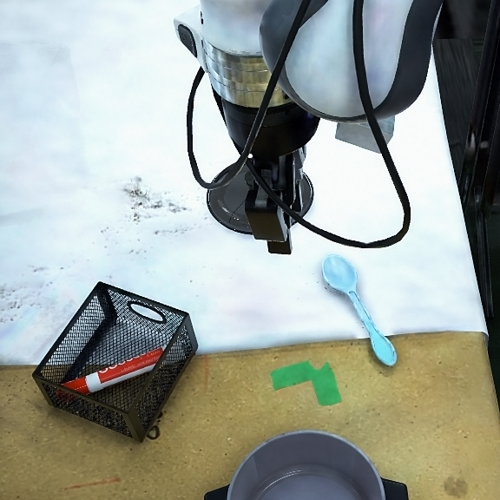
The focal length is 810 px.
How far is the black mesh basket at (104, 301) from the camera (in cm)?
72.7
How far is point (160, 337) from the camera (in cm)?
81.0
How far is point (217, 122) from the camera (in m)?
1.032
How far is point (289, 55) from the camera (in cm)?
45.5
